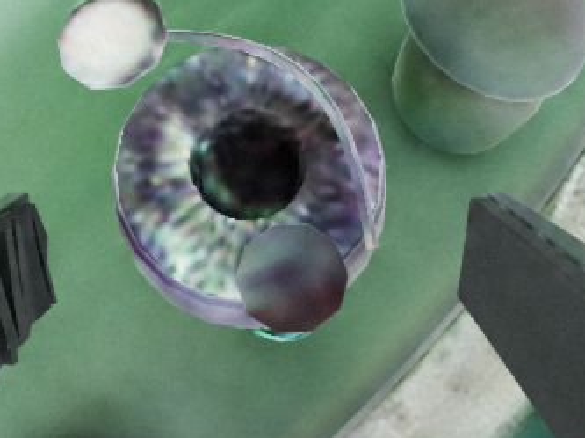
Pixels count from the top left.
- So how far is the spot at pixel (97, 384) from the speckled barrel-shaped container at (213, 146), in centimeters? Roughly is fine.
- 11 centimeters
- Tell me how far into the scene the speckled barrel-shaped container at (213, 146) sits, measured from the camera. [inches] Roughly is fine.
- 3 inches
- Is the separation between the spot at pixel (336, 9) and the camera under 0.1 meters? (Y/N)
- N
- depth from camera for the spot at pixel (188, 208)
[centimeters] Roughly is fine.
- 8 centimeters
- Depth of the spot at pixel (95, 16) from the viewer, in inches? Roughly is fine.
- 3 inches
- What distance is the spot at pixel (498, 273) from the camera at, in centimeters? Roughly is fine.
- 7 centimeters
